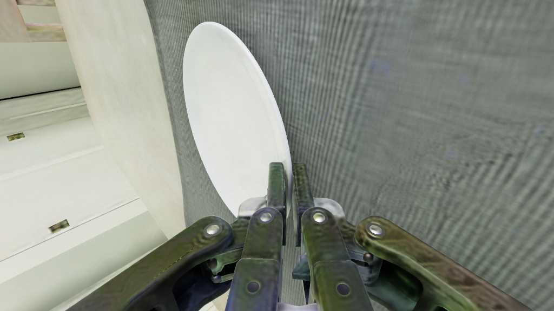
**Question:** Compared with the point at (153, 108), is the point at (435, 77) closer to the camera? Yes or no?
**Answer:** Yes

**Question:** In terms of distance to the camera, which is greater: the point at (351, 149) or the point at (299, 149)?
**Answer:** The point at (299, 149)

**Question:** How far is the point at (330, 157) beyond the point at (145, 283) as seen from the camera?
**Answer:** Roughly 71 mm

